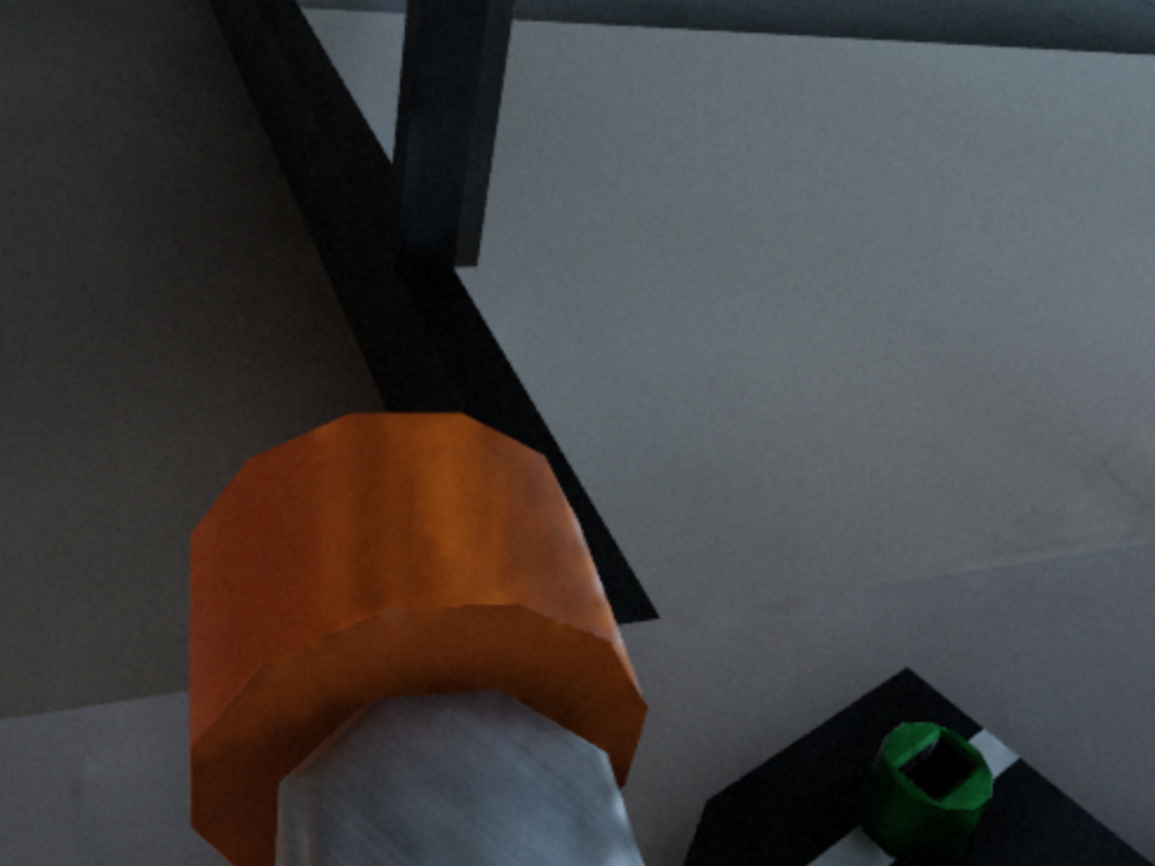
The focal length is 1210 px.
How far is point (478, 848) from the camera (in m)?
0.10
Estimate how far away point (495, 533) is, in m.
0.12
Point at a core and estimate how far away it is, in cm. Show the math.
Location: (909, 805)
Endpoints: (892, 858), (956, 732)
Apparent span = √((956 − 892)² + (858 − 732)²) = 141 px
Real span ≈ 1.8 cm
Distance = focal length × real span / apparent span = 1210 × 1.8 / 141 = 15.4 cm
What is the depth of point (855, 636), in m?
0.22
